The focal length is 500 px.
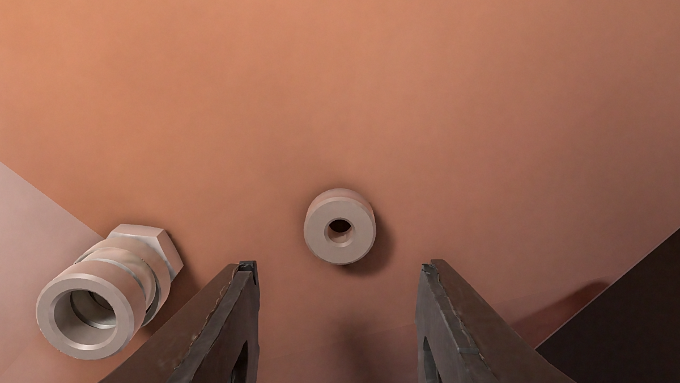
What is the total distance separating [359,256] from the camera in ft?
0.39

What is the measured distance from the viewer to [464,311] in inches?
2.78

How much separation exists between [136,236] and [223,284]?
47 mm

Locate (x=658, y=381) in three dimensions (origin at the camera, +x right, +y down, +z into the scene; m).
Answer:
(0.653, 0.388, 1.019)

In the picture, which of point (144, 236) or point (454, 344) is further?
point (144, 236)

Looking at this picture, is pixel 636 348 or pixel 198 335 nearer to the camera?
pixel 198 335

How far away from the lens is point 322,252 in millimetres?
118

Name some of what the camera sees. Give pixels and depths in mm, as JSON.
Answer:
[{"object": "thick metal ring", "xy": [331, 250], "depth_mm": 118}]

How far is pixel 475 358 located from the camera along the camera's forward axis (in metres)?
0.06

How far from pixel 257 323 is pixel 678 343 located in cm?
117.2

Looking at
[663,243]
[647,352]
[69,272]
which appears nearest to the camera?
[69,272]

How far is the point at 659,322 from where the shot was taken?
98.4 centimetres

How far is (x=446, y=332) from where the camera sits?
2.60 inches

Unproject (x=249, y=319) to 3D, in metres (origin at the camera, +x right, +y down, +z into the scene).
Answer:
(-0.015, 0.022, 0.086)

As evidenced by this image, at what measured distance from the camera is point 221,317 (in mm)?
71

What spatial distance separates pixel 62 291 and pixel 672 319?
1.16m

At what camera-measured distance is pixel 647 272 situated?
3.137 feet
